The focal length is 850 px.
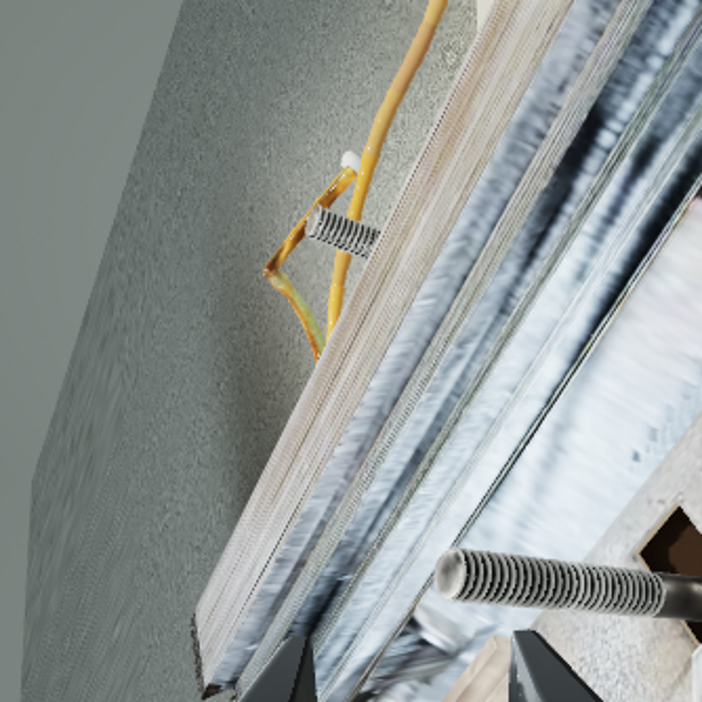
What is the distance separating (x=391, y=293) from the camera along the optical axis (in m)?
0.23

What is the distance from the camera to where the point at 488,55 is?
21.5cm

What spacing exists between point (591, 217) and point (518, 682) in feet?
0.42

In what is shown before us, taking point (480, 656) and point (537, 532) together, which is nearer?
point (537, 532)

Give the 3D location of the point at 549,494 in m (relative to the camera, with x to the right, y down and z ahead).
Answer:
(0.056, 0.041, 0.236)

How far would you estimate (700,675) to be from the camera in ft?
0.66

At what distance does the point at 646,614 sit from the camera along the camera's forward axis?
0.20m

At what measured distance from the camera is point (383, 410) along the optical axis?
239 millimetres

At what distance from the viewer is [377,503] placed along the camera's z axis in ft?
0.80

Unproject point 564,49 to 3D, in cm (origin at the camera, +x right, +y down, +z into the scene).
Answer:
(4.8, -6.7, 19.3)

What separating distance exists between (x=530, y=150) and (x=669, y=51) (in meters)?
0.04

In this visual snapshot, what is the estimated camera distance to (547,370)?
214mm

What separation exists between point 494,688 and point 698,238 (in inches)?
6.57

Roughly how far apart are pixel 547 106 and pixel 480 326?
0.06 metres

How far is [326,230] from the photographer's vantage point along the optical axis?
0.31m

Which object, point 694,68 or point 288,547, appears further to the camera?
point 288,547

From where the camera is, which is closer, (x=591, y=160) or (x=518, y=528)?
(x=591, y=160)
